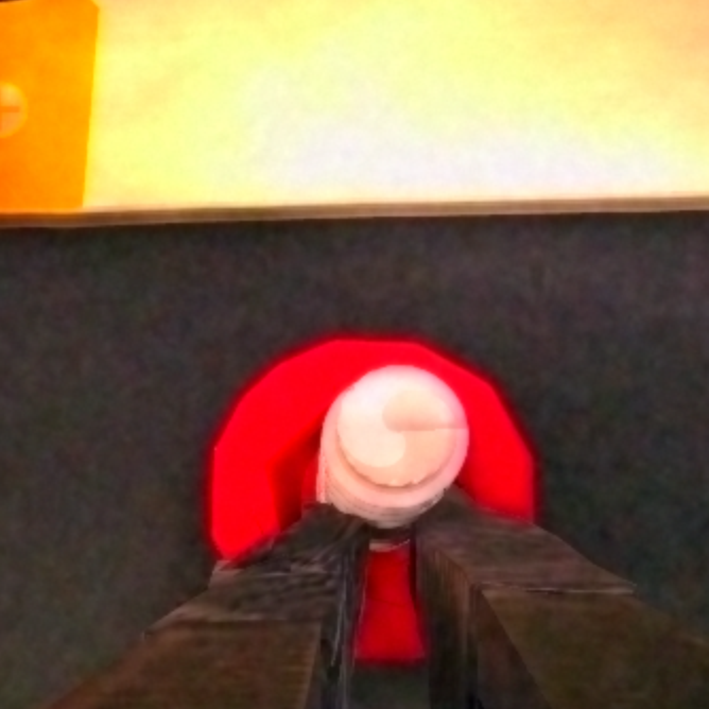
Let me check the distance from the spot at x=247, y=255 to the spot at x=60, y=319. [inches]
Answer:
~0.9 in
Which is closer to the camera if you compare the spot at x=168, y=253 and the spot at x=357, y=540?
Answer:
the spot at x=357, y=540
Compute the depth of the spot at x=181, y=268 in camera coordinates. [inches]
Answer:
~7.0 in
